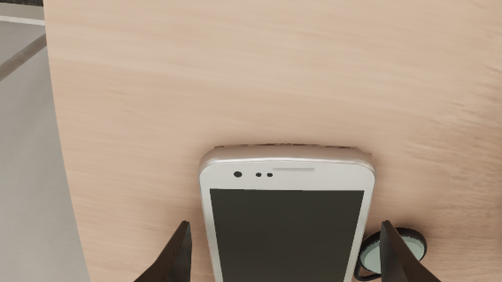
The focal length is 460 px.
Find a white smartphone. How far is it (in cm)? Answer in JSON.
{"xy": [282, 247], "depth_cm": 19.4}
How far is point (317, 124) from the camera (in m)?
0.161
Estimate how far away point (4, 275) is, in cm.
42.1
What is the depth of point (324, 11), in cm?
13.4
